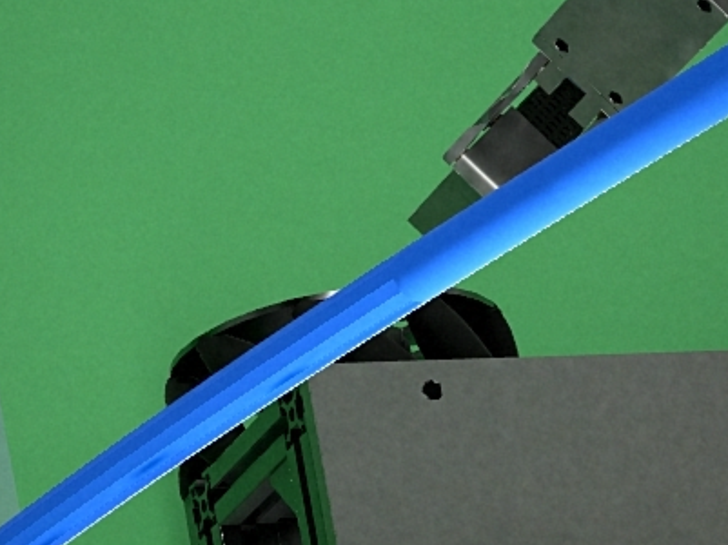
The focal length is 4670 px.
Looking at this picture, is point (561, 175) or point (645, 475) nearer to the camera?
point (561, 175)

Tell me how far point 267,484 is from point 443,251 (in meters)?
1.525

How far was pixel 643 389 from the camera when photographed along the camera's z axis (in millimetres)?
2178

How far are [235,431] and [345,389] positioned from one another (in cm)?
19.3

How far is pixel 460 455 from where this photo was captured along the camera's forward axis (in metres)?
2.130

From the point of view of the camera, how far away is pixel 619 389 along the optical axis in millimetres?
2174

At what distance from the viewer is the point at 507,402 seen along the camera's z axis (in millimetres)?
2149

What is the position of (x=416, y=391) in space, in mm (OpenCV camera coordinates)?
(24, 54, 2135)

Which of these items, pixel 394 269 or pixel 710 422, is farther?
pixel 710 422

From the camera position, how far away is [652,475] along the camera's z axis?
216.2 centimetres

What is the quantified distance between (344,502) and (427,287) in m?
1.441

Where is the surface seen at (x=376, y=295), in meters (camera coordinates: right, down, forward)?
(0.002, 0.003, 0.668)

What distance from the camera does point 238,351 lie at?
7.557 feet

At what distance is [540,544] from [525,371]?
84 mm

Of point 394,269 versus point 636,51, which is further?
point 636,51

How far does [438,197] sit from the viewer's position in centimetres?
155.3

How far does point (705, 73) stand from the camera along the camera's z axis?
61.6 centimetres
